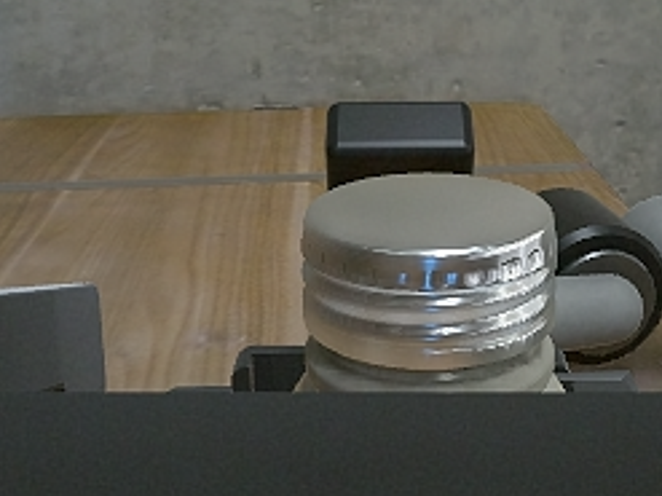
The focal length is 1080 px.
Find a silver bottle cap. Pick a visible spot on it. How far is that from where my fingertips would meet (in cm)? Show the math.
Where the fingertips would meet: at (411, 339), depth ≈ 12.4 cm
Silver bottle cap: at (451, 269), depth ≈ 14.5 cm
Forward = object depth − fingertip depth = 14.5 − 12.4 = 2.1 cm
Right of the fingertips ≈ 0.6 cm
Down from the fingertips ≈ -0.6 cm
Total distance = √(forward² + right² + down²) = √(2.1² + 0.6² + (-0.6)²) = 2.3 cm
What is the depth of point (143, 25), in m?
0.994
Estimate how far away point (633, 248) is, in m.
0.440
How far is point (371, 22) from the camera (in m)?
1.003
